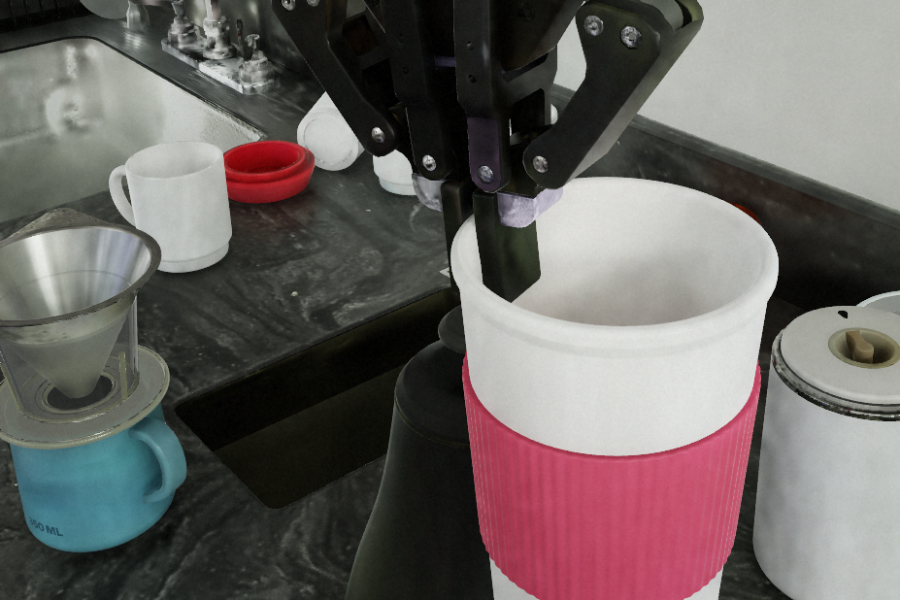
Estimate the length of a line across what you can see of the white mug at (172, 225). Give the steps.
Actual size ≈ 11.2 cm
Edge pixels: (163, 143), (178, 272)
Apparent size = √((178 − 163)² + (272 − 143)²) = 130 px
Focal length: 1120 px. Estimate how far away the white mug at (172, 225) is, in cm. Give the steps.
Distance = focal length × actual size ÷ apparent size = 1120 × 11.2 ÷ 130 = 96.5 cm
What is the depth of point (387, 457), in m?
0.52
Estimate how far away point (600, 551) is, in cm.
30.3
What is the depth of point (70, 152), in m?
1.54
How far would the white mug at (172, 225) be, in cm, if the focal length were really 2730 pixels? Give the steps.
Distance = focal length × actual size ÷ apparent size = 2730 × 11.2 ÷ 130 = 235.2 cm
